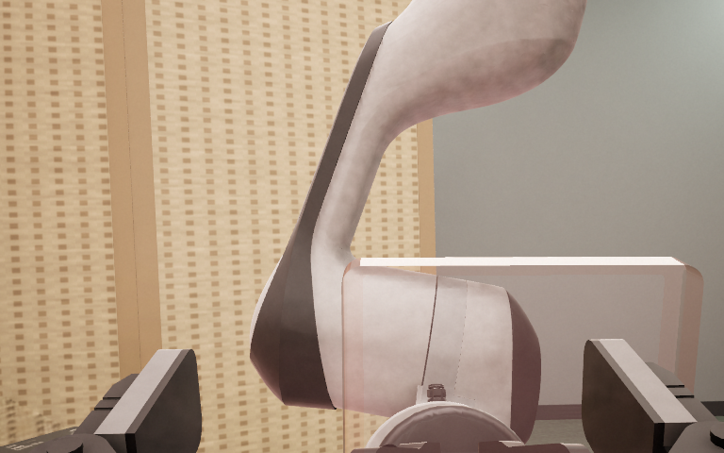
Which is the far one, point <348, 212> or point <221, 415>?

Point <221, 415>.

So which is further, point <601, 416> or point <348, 38>?

Point <348, 38>.

Can you measure point <348, 38> to point <348, 212> in cm?

90.8 centimeters.

What is the distance between the camera and point <297, 129> in cm?

124.3 centimeters.

Where along the depth axis is point <78, 99>, counting from the camera in cm?

110.0 centimeters.

How far apart, point to point, are point <297, 129> and point <221, 415> in cm?

50.5 centimeters.

